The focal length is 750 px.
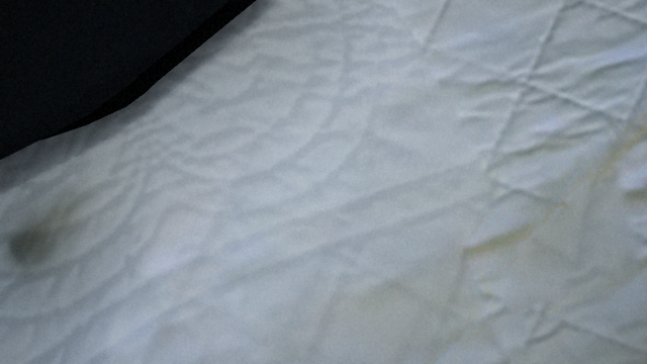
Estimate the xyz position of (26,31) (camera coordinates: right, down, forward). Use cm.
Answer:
(-7.8, -3.9, 19.7)

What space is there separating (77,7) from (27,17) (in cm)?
1.3

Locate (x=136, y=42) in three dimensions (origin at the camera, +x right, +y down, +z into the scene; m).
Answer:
(-0.049, -0.036, 0.197)

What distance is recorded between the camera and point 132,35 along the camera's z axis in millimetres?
197

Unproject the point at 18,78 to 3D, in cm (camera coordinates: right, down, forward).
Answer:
(-7.9, -2.7, 19.5)

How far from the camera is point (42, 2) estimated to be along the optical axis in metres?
0.198

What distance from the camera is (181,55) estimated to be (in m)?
0.209

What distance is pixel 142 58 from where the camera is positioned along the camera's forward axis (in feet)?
0.651

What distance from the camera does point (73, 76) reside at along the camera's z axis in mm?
195

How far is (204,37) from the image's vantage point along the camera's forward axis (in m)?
0.210

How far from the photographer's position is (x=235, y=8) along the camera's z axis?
211 millimetres

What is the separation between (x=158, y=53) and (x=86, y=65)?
1.9 cm

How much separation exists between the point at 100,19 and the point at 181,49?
0.023 m

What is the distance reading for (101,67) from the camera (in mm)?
196

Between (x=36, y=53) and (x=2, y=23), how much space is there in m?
0.012

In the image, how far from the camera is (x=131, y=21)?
19.8 centimetres

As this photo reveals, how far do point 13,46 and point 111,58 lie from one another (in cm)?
2.6
